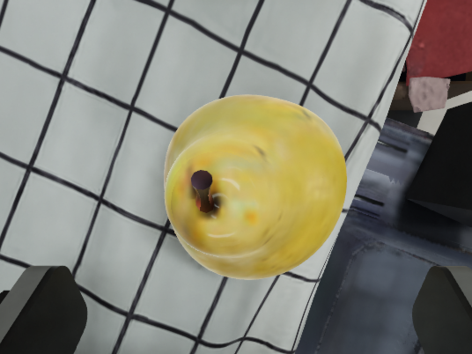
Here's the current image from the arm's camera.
<question>How far must you still advance to be level with the yellow pear, in metres?</question>
<answer>Around 0.022 m.</answer>
<question>Is the spot at pixel (23, 239) on the gripper's right or left side?</question>
<answer>Left.</answer>
<question>How far should the hand move laterally to line up with the yellow pear, in metres?</question>
<answer>0.009 m to the right.</answer>
<question>With respect to the gripper, is the spot at pixel (7, 136) located on the left or on the right?</question>
<answer>Left.</answer>
<question>Going 0.12 m along the direction the fingers point: short of the spot at pixel (7, 136) still? Yes or no?</question>
<answer>No.</answer>
<question>The spot at pixel (23, 239): how far in front of the fingers, along the direction the hand points, in metres?</question>
<answer>Around 0.069 m.</answer>
